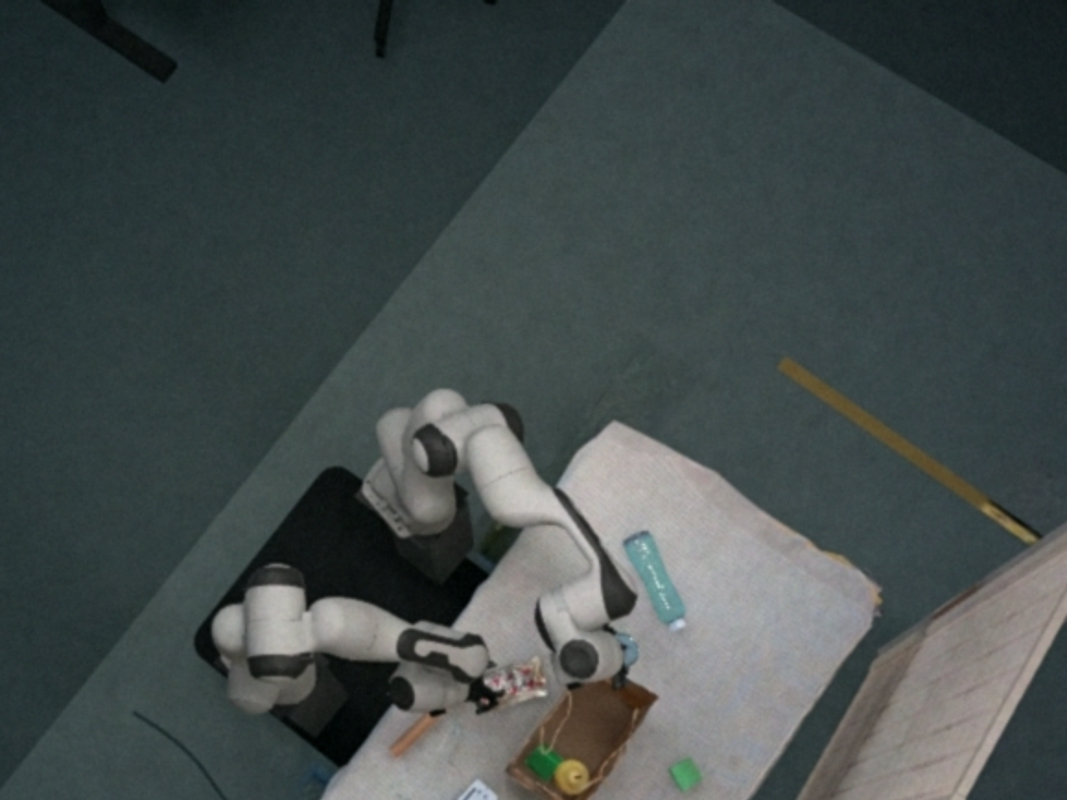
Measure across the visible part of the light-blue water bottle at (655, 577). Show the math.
Real span ≈ 20.9 cm
Edges: (634, 534), (676, 620)
Apparent span = √((676 − 634)² + (620 − 534)²) = 96 px
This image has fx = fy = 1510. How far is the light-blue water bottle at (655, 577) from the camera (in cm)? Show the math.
Depth = focal length × real span / apparent span = 1510 × 20.9 / 96 = 328.7 cm
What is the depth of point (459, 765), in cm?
333.2
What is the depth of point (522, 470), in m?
2.691
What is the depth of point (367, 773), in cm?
334.8
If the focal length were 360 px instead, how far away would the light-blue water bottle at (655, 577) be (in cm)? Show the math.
Depth = focal length × real span / apparent span = 360 × 20.9 / 96 = 78.4 cm
